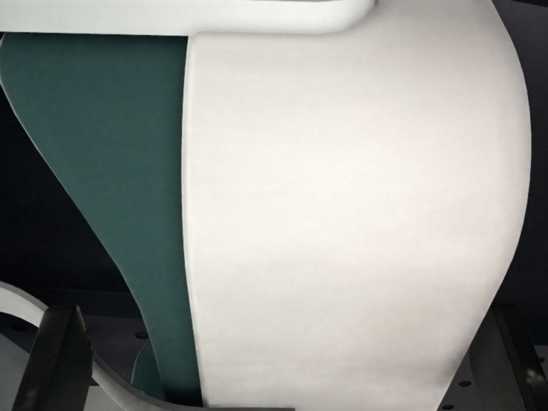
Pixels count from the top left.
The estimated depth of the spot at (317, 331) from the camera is 0.111 m.
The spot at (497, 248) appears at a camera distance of 0.097 m.
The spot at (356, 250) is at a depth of 0.097 m.
